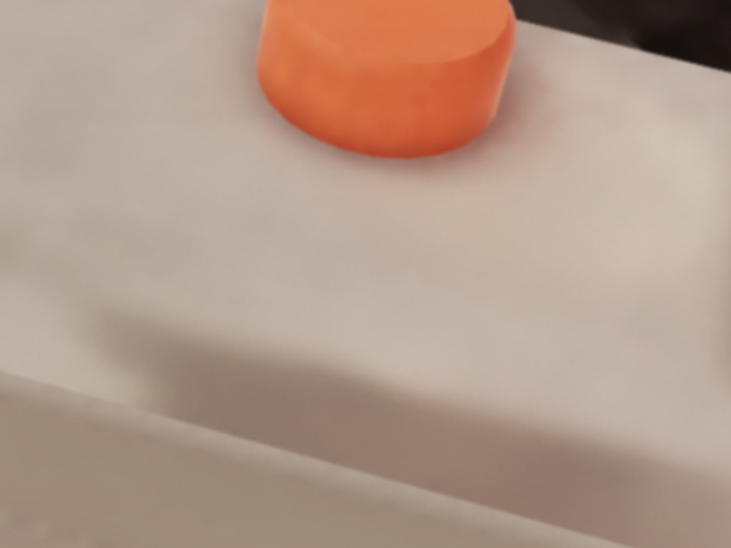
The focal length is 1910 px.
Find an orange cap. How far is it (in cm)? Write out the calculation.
Position in the image: (405, 59)
Edge pixels: (263, 18), (507, 70)
Span in the image = sqrt((507 - 263)**2 + (70 - 18)**2) = 249 px
Actual span ~ 2.8 cm
Depth = focal length * actual span / span in the image = 1910 * 2.8 / 249 = 21.5 cm
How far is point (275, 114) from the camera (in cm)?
21.6
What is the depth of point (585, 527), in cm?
17.7
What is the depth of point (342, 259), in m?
0.200
